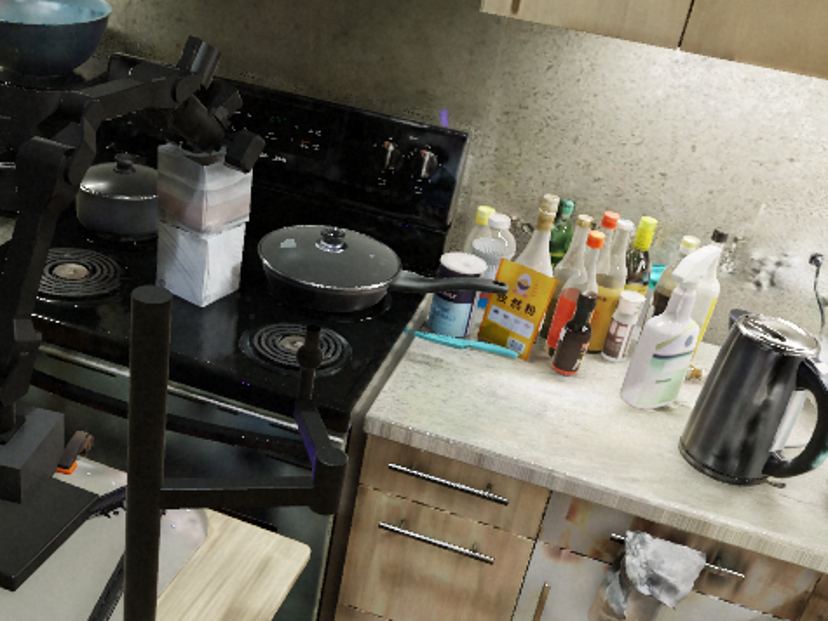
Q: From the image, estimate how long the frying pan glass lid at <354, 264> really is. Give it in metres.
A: 0.26
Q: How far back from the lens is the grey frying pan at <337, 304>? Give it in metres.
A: 1.71
